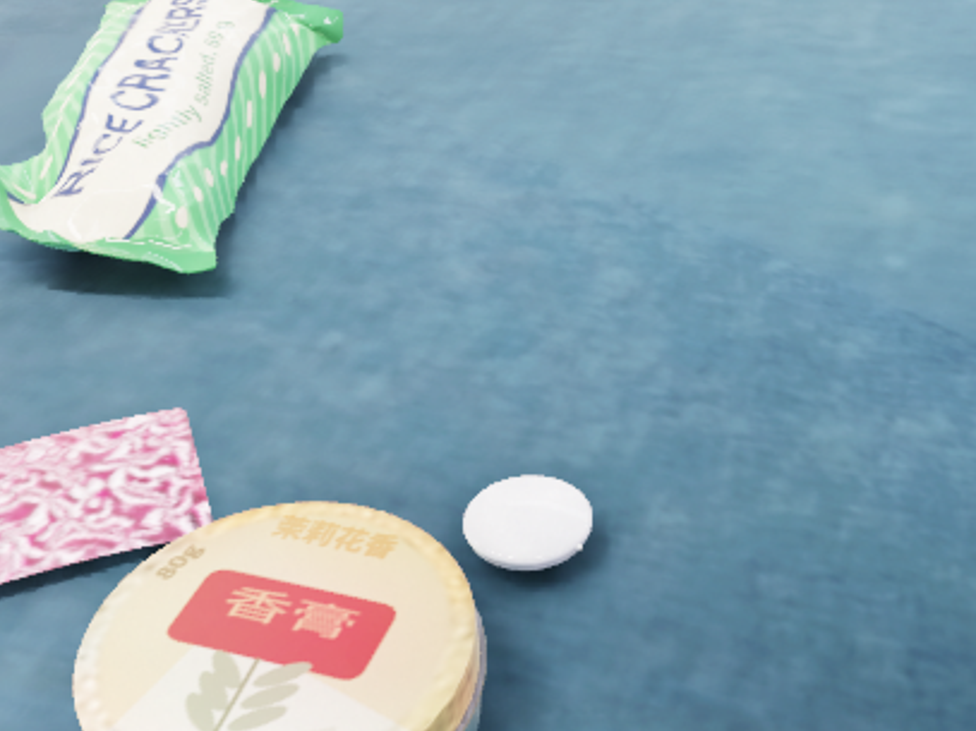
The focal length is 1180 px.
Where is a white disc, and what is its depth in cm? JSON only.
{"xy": [540, 514], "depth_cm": 26.1}
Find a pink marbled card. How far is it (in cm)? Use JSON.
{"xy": [130, 506], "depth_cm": 28.8}
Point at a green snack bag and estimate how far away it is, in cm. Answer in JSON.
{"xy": [212, 63], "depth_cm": 41.4}
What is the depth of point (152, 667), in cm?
21.7
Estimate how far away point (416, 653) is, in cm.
21.3
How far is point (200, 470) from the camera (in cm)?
29.9
